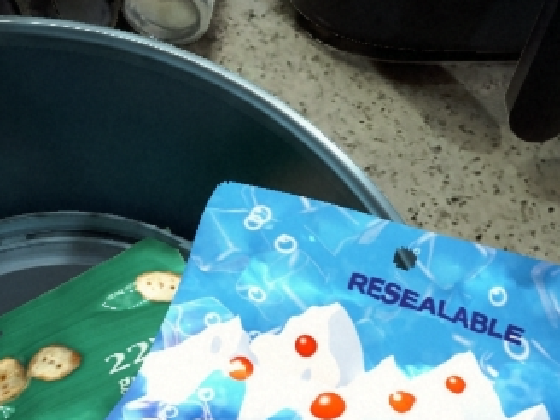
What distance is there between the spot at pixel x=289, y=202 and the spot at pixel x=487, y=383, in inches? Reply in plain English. Straight-line distance, the spot at pixel x=289, y=202 to the spot at pixel x=487, y=383: 2.1 in.
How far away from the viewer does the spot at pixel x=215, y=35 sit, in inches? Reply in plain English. The camera sees the spot at pixel x=215, y=35 at a depth of 14.6 in.
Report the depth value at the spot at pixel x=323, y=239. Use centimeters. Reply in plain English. Seen from the camera, the spot at pixel x=323, y=239 lies at a depth of 12.2 cm.
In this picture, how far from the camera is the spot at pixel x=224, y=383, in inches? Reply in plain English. Looking through the camera, the spot at pixel x=224, y=383 is about 4.4 in away.
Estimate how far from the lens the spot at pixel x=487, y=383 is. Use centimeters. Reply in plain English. Along the camera's viewing axis, the spot at pixel x=487, y=383 is 10.9 cm out.
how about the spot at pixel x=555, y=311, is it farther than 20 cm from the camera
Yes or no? no
